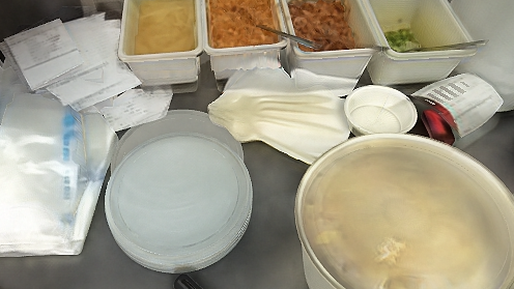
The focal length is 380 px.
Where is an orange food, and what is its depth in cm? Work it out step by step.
Pixel: (243, 4)
Edges: (210, 19), (272, 15)
Apparent span = sqrt((272 - 210)^2 + (19 - 15)^2) = 62 px
Physical span ≈ 7.0 cm
Distance = focal length * physical span / apparent span = 380 * 7.0 / 62 = 42.9 cm
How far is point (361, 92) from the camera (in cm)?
42.8
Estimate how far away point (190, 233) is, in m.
0.34
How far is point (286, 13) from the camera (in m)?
0.42
